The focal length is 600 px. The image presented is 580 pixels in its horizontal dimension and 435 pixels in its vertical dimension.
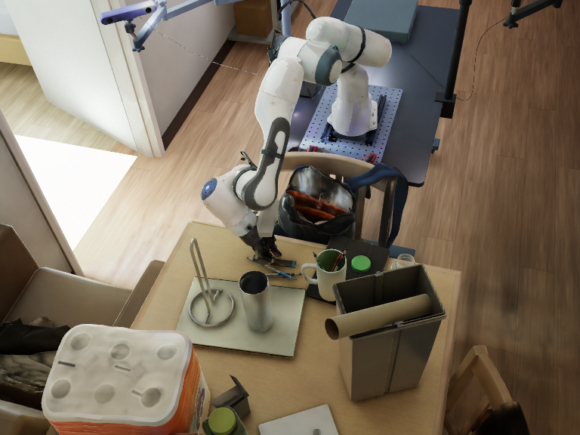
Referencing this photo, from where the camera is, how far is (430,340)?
1.39m

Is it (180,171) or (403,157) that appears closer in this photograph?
(403,157)

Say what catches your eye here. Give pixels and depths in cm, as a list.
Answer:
- wooden chair (476, 358): 153.4 cm
- metal loop stand (213, 300): 174.5 cm
- gray tall bin (381, 371): 145.9 cm
- steel tumbler (251, 284): 163.4 cm

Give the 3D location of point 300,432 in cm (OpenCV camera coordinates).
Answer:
(2.6, 54.0, 150.3)

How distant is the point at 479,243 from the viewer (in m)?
2.87

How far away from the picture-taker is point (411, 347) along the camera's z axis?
139.3 cm

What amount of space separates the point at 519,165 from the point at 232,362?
2208 millimetres

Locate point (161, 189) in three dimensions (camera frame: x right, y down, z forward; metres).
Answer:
(-0.694, -0.149, 3.226)

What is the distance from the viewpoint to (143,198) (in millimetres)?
3186

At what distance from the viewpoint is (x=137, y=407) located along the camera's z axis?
1271 millimetres

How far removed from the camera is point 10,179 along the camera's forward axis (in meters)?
2.25

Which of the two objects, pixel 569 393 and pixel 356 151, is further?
pixel 569 393

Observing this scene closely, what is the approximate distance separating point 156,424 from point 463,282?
182.6 centimetres

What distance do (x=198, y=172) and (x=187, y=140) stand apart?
0.947ft

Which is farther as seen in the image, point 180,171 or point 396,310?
point 180,171

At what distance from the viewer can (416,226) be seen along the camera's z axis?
9.723 feet

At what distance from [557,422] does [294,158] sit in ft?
4.66

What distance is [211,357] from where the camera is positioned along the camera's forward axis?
5.474 ft
